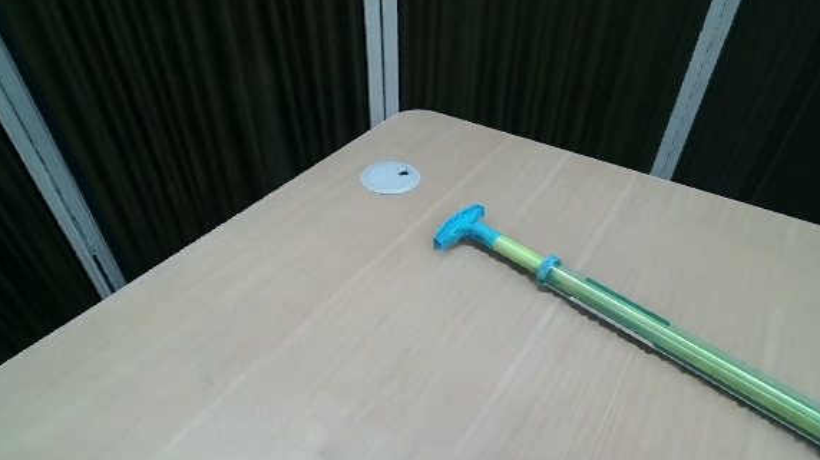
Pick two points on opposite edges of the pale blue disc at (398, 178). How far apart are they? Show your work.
Real span: about 7.0 cm
Opposite edges: (362, 178), (418, 178)
Span in pixels = 418 - 362 = 56 px
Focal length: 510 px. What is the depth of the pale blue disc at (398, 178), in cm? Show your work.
Depth = focal length * real span / span in pixels = 510 * 7.0 / 56 = 63.8 cm
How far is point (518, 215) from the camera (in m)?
0.59
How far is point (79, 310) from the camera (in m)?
0.86
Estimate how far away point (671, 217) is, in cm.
59.9
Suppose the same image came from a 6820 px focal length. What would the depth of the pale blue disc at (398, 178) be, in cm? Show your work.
Depth = focal length * real span / span in pixels = 6820 * 7.0 / 56 = 852.5 cm
